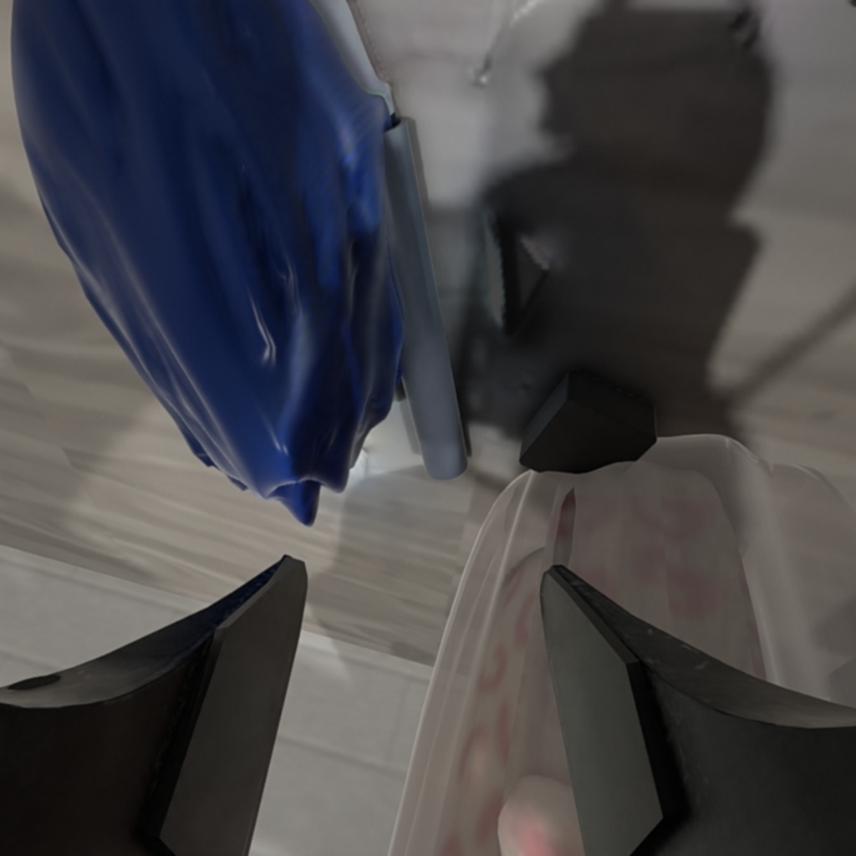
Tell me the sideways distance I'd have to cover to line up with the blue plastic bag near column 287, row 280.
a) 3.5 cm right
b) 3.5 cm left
b
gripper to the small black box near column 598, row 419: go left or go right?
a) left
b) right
b
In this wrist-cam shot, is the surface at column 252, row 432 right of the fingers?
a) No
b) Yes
a
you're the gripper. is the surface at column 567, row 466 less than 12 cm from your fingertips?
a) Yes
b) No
b
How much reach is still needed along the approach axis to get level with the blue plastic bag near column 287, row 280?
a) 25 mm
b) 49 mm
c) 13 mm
b
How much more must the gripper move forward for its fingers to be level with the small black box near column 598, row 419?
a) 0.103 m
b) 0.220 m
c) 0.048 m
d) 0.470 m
a
